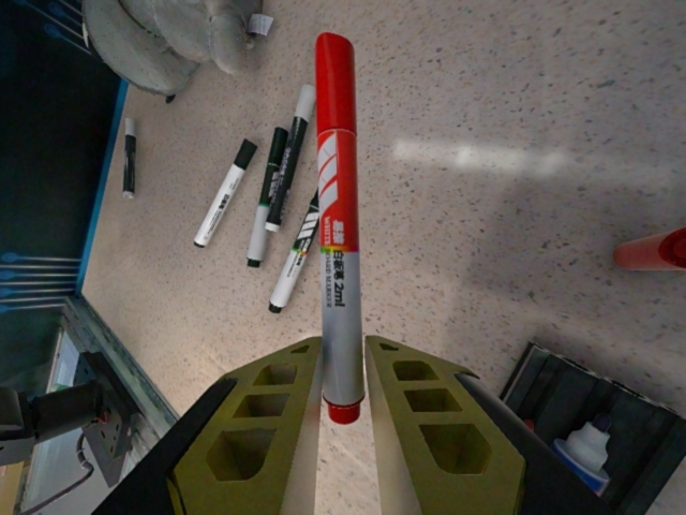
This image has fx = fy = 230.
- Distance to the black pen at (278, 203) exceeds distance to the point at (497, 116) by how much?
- That's about 0.070 m.
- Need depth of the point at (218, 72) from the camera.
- The camera is 0.316 m from the point at (218, 72).
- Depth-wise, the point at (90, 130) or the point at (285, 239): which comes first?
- That would be the point at (285, 239).
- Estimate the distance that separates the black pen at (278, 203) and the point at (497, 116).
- I get 0.188 m.
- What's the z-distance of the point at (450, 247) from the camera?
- Around 0.165 m.
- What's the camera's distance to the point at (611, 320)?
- The depth is 0.125 m.
